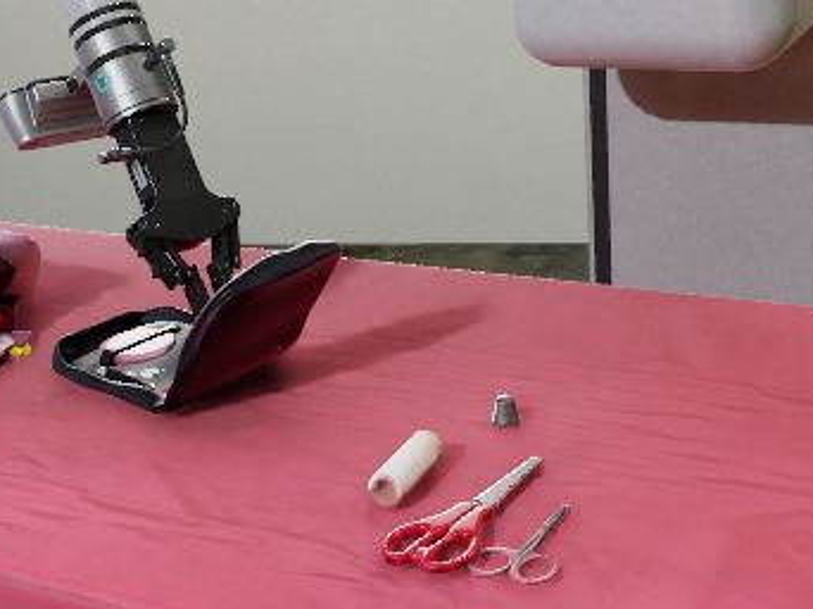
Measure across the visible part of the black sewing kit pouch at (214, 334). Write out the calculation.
Physical size ≈ 18.7 cm
Edges: (83, 387), (320, 293)
Size in the image = √((320 - 83)² + (387 - 293)²) = 255 px
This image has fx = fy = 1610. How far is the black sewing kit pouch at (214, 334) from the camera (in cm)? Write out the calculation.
Distance = focal length · physical size / size in the image = 1610 · 18.7 / 255 = 118.1 cm
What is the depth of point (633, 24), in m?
1.132
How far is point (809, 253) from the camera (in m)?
1.328
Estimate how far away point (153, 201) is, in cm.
117.2
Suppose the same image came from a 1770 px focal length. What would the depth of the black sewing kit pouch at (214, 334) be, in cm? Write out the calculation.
Distance = focal length · physical size / size in the image = 1770 · 18.7 / 255 = 129.8 cm
